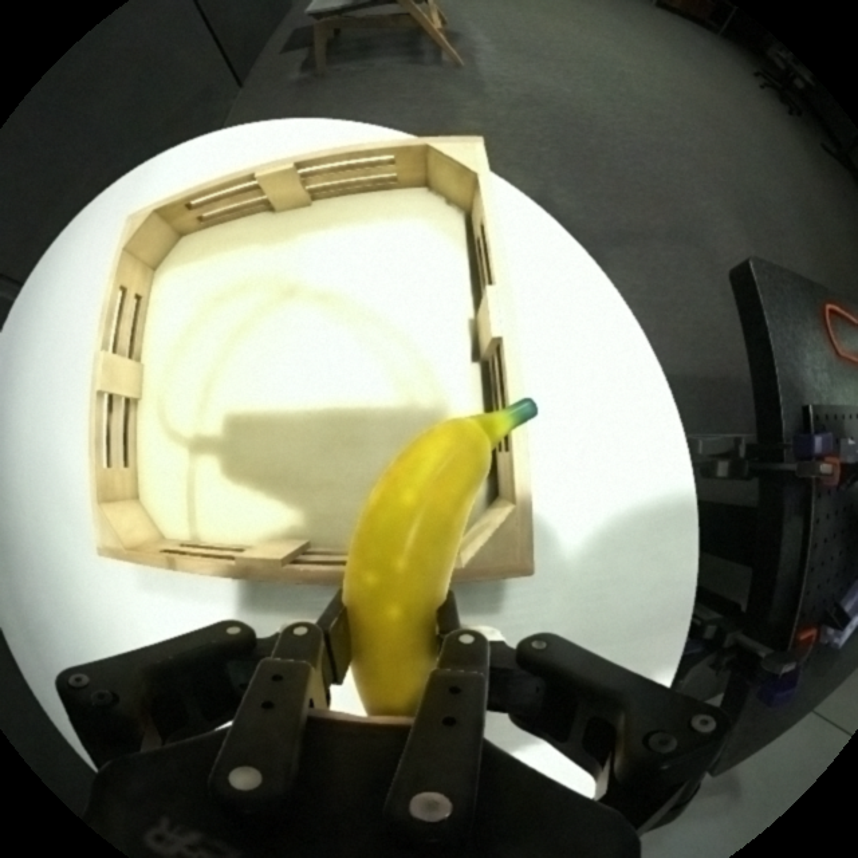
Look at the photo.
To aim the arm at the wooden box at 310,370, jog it 6.6 cm to the left and 11.5 cm up.
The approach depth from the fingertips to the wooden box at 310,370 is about 9.5 cm.
